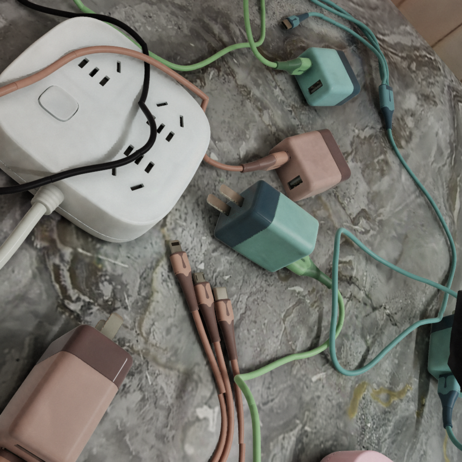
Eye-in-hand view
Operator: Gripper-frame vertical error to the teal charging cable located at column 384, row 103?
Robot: In the end effector frame, the vertical misalignment between the approach axis and the teal charging cable located at column 384, row 103 is 0.5cm up.
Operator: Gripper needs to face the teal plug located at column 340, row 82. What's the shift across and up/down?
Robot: In the plane perpendicular to the gripper's axis, the tool must move to align with the teal plug located at column 340, row 82 by 9.0cm to the right and 2.5cm up.
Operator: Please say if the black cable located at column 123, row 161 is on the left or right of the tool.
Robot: In the photo, the black cable located at column 123, row 161 is found to the left of the gripper.
